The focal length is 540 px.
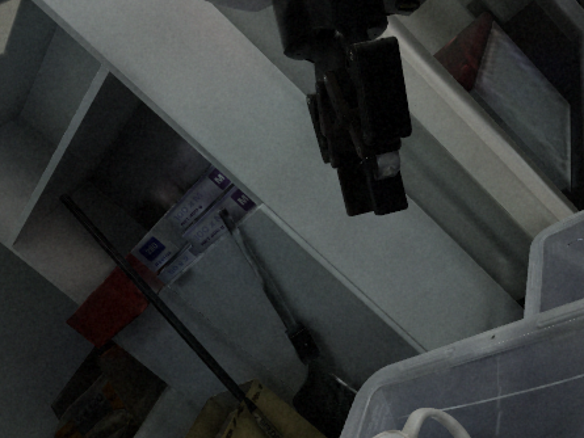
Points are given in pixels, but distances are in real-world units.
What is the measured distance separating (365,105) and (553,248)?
102.3 centimetres

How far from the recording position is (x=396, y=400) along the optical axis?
673mm

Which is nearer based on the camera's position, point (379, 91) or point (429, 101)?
point (379, 91)

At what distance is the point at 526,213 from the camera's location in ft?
4.36

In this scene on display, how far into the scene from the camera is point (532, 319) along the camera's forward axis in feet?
1.87

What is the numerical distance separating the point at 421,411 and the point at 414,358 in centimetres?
24.3

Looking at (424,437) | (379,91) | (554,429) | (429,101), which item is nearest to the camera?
(379,91)

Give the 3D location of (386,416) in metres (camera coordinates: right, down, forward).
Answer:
(0.118, 0.245, 0.667)

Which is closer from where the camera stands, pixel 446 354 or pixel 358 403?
pixel 446 354

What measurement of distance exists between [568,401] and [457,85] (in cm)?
98.0

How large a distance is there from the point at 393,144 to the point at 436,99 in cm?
97.0

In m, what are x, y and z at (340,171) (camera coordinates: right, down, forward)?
(0.037, -0.036, 0.409)

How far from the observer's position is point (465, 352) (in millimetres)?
620

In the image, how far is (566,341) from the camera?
1.721 feet

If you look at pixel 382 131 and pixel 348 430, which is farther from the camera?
pixel 348 430

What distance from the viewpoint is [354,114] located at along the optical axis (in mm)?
348

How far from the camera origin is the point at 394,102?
0.32 m

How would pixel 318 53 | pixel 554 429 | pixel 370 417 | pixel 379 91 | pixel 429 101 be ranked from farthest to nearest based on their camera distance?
pixel 429 101 > pixel 370 417 > pixel 554 429 > pixel 318 53 > pixel 379 91

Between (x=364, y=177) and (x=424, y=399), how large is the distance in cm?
34.5

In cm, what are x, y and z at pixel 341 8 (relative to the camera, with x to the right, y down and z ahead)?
(3.2, -13.3, 34.1)

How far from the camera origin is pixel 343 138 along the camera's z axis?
40.4 centimetres

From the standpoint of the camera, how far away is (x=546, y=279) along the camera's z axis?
1.12 metres

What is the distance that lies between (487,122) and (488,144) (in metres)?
0.09
